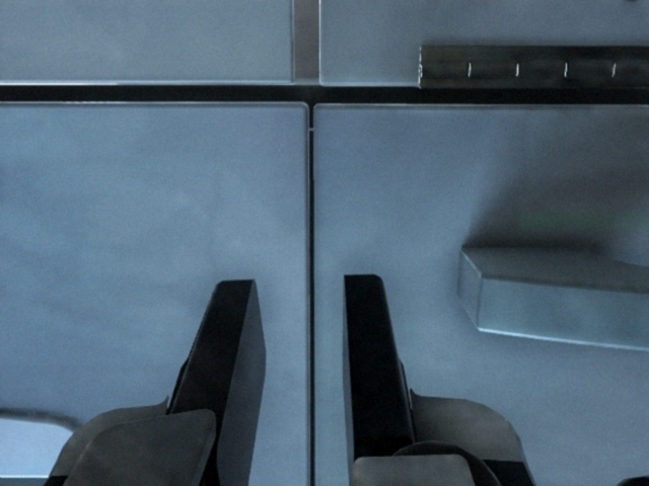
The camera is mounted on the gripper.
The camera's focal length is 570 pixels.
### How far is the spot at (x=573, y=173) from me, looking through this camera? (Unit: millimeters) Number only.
114

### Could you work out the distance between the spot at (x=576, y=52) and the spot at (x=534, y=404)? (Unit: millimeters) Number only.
76

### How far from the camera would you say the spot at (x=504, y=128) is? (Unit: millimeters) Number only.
112

